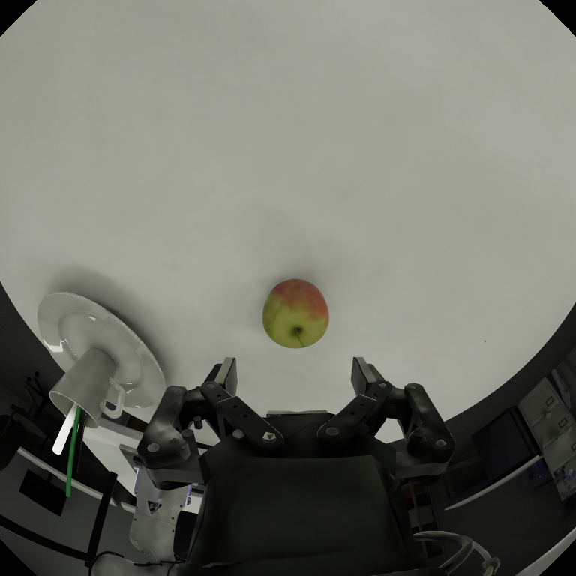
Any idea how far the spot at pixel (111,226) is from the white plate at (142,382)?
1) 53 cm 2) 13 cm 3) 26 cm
3) 26 cm
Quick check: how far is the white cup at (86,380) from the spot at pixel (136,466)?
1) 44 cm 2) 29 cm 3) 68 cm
1) 44 cm
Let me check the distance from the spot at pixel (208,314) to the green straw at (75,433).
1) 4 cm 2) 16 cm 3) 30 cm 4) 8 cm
3) 30 cm
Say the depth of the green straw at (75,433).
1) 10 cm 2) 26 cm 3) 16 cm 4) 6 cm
2) 26 cm
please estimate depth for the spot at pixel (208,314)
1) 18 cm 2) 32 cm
2) 32 cm
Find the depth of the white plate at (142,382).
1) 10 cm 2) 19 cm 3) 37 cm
3) 37 cm
